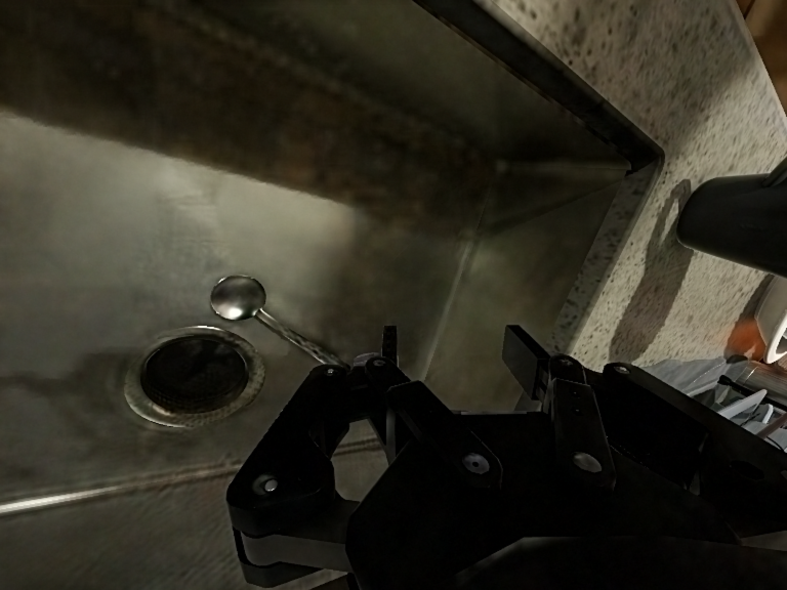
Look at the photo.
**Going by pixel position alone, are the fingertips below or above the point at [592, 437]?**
The fingertips appear above the point at [592, 437] in the shot.

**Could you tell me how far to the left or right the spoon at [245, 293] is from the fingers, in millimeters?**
From here, 159 mm left.

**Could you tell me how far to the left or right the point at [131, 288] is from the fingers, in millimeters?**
From here, 228 mm left.

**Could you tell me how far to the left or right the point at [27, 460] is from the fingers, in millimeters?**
From here, 320 mm left.

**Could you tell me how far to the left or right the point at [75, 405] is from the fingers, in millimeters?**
From here, 283 mm left.

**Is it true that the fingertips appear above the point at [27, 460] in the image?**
Yes.

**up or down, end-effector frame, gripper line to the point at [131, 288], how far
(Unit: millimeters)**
Moving 11 mm up aligns it.

